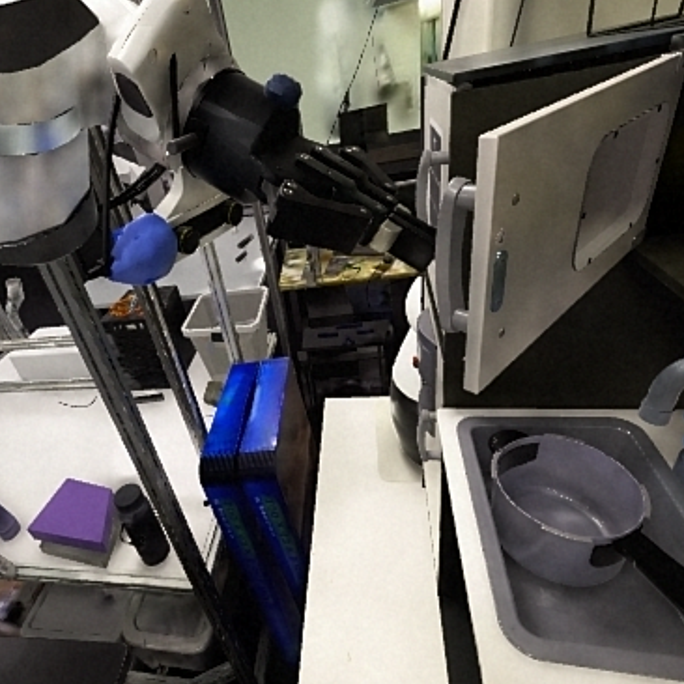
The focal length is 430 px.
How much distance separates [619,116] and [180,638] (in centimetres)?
162.7

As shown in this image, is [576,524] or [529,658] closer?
[529,658]

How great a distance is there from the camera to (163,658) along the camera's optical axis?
1416mm

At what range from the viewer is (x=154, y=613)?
4.532 feet

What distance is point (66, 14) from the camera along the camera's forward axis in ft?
0.706

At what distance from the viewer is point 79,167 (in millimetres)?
270

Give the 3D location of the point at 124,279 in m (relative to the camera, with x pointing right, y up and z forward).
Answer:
(-0.154, 0.044, 0.273)

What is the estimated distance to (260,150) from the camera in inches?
10.27

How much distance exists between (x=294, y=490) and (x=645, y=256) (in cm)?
97.3

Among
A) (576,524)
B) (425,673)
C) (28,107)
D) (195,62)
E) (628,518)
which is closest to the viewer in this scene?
(28,107)

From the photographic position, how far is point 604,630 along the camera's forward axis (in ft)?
1.463

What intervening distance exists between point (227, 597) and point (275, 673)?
307 millimetres

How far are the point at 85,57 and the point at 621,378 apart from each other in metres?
0.589

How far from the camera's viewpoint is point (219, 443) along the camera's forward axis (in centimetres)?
108.0

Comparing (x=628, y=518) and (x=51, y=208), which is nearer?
(x=51, y=208)

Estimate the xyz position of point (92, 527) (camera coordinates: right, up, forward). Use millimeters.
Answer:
(-704, -511, 1093)

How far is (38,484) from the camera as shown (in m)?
1.327
